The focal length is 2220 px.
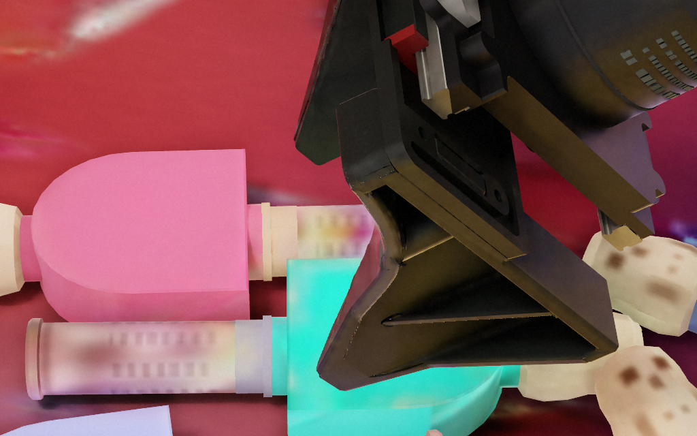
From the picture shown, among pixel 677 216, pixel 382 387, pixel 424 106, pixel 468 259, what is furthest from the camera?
pixel 677 216

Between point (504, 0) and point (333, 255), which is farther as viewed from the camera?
point (333, 255)

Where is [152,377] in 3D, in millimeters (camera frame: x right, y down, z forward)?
(-55, 45, 619)

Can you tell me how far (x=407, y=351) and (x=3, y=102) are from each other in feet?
0.66

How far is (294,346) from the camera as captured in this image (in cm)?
61.5

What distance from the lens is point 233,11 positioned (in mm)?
718

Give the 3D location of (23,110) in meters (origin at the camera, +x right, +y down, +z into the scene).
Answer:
(-0.102, -0.034, 0.694)

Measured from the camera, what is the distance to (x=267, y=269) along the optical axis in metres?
0.64

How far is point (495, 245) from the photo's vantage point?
48.5 centimetres

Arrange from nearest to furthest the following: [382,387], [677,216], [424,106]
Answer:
[424,106] < [382,387] < [677,216]

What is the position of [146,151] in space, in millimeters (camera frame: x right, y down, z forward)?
(-63, -20, 686)

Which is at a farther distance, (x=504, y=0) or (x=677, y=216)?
(x=677, y=216)

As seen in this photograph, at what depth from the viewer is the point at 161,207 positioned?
2.104 feet

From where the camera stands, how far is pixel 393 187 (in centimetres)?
46.4

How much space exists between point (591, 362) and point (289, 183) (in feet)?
0.38

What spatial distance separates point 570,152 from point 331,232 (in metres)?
0.15

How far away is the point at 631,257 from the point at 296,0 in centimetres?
15.3

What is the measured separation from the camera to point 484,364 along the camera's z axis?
54.7 centimetres

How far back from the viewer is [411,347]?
21.75 inches

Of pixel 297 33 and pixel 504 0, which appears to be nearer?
pixel 504 0

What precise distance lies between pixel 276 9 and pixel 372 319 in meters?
0.20

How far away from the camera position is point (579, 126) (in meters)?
0.50
